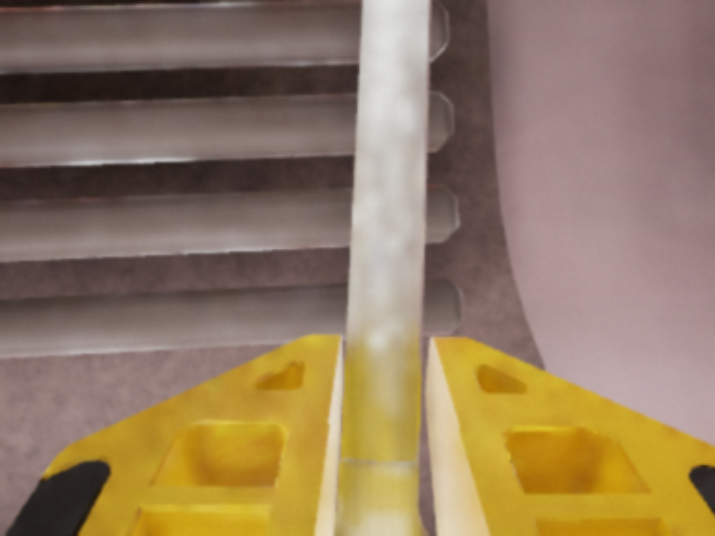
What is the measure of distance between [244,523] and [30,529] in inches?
0.69

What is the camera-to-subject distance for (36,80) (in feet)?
0.532

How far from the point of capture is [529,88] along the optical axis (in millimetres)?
157

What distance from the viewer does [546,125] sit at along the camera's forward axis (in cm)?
15.3

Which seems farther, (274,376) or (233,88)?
(233,88)

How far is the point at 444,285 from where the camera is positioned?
15.7 cm

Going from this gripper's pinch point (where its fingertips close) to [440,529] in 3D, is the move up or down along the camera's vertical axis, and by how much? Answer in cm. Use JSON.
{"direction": "down", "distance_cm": 2.0}

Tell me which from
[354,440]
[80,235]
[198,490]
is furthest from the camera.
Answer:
[80,235]

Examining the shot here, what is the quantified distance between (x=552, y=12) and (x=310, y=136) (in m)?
0.055

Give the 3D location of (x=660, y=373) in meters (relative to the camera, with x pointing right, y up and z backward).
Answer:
(0.056, -0.019, -0.137)

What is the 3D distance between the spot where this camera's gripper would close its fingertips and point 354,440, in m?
0.011

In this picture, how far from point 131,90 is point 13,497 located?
0.301 feet

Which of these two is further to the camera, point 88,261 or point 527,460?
point 88,261

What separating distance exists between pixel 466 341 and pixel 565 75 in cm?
7.9

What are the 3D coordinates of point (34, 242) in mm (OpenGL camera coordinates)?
(-65, 5, -150)

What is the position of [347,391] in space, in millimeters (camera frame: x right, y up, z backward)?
(-1, -17, -100)

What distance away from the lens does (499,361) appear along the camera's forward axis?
0.086 m

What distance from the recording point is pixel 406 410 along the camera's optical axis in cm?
9.9

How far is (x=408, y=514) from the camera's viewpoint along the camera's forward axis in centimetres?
9.8

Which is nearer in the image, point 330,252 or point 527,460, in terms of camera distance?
point 527,460

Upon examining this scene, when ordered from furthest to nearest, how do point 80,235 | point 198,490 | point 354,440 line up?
point 80,235, point 354,440, point 198,490

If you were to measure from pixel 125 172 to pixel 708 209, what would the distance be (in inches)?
4.57

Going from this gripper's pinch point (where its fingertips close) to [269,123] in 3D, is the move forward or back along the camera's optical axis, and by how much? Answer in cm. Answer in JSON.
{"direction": "forward", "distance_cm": 5.5}

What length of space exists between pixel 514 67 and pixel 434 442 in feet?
0.317

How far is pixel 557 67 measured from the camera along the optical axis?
149mm

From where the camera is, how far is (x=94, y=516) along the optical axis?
0.205ft

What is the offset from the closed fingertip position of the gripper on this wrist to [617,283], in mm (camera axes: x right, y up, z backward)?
(46, 9, -42)
